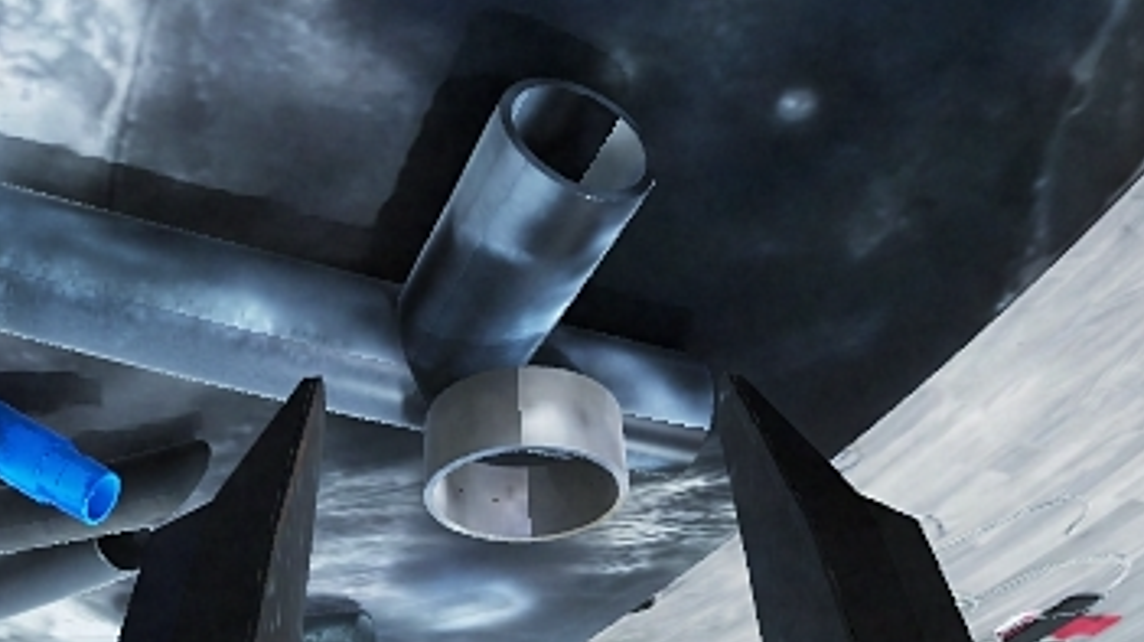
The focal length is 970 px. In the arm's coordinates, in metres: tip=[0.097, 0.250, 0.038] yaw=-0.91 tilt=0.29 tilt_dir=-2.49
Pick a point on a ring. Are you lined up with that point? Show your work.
Ring: pixel (598, 493)
Going straight down, the gripper lands at: (503, 17)
Error right in the picture ≈ 0.023 m
Error up in the picture ≈ -0.095 m
Picture right, in the arm's axes = (cos(yaw), sin(yaw)) = (cos(-0.91), sin(-0.91)) = (0.614, -0.790)
Picture up, in the arm's axes = (-sin(yaw), cos(yaw)) = (0.790, 0.614)
Move = error right * picture right + error up * picture up = 0.023 * (0.614, -0.790) + (-0.095) * (0.790, 0.614) = (-0.061, -0.076) m
Target = tip + move = (0.097, 0.250) + (-0.061, -0.076) = (0.036, 0.174) m
Distance to move = sqrt((-0.061)^2 + (-0.076)^2) = 0.097 m
Lined up (within 0.02 m)? 0.097 >= 0.02, so no
